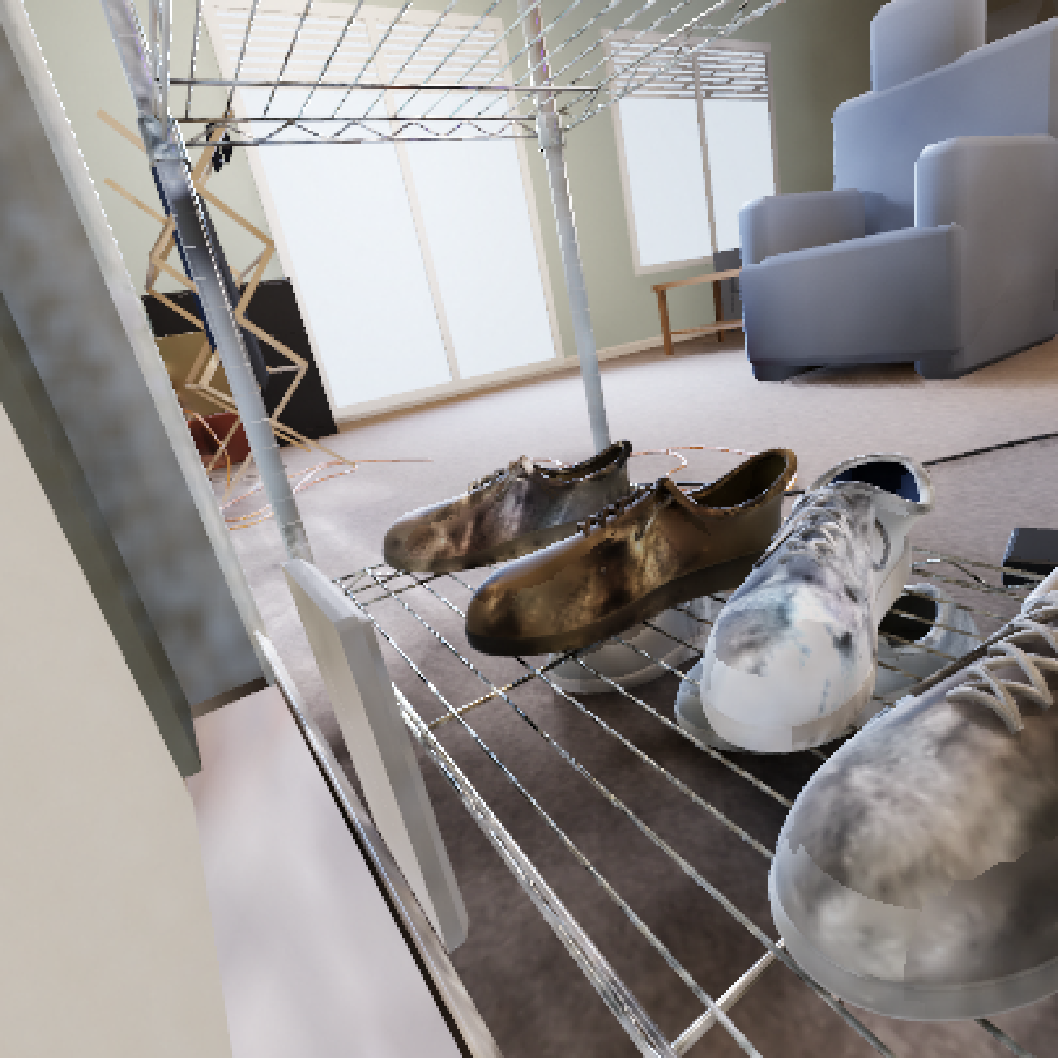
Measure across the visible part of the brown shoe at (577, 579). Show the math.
Physical span ≈ 25.2 cm
Edge pixels: (465, 624), (783, 499)
Apparent span = √((783 - 465)² + (624 - 499)²) = 342 px
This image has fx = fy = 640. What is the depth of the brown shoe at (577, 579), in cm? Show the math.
Distance = focal length × physical span / apparent span = 640 × 25.2 / 342 = 47.2 cm
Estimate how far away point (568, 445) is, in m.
1.92
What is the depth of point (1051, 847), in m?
0.19
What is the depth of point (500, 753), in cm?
60.8
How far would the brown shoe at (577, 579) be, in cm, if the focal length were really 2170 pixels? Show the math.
Distance = focal length × physical span / apparent span = 2170 × 25.2 / 342 = 159.9 cm
